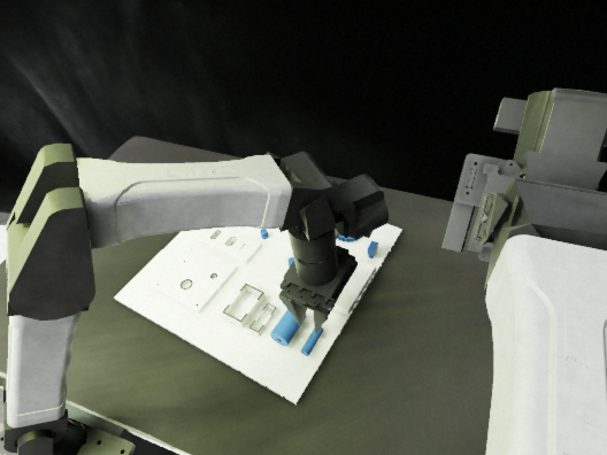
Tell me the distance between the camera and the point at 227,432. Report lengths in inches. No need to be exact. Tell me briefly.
Roughly 23 inches from the viewpoint.
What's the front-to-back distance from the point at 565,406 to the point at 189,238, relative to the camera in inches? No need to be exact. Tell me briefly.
About 27 inches.
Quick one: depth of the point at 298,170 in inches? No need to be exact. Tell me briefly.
Around 18 inches.
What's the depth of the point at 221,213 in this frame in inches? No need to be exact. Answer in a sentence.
The point at 221,213 sits about 16 inches away.
